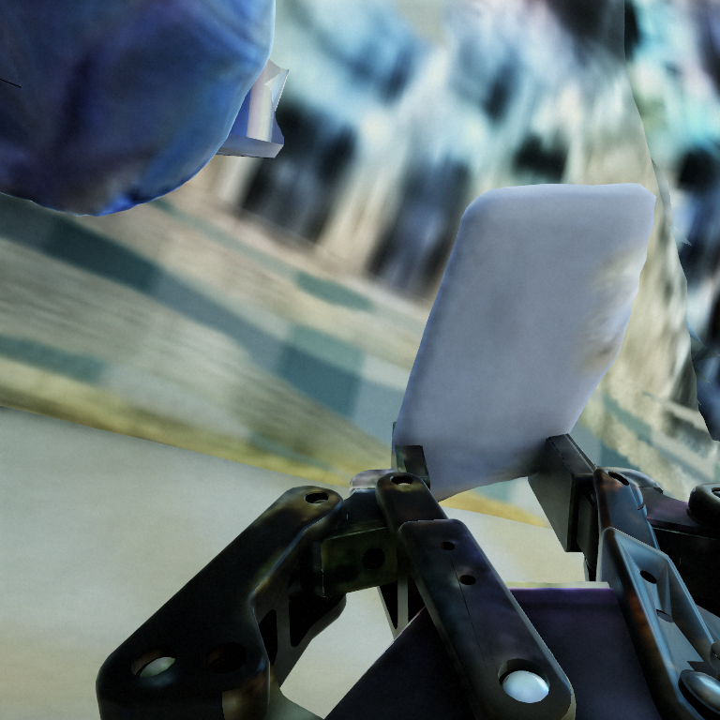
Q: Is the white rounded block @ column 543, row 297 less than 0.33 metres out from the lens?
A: yes
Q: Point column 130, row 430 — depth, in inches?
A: Point column 130, row 430 is at a depth of 8.3 inches.
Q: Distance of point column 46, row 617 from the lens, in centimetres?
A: Measured from the camera, point column 46, row 617 is 17.9 centimetres away.
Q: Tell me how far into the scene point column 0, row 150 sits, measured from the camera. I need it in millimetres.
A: Point column 0, row 150 lies at roughly 127 millimetres from the camera.
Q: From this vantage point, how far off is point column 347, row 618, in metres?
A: Relative to the camera, point column 347, row 618 sits at a depth of 0.223 metres.
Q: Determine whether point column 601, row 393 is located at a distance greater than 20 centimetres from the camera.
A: yes
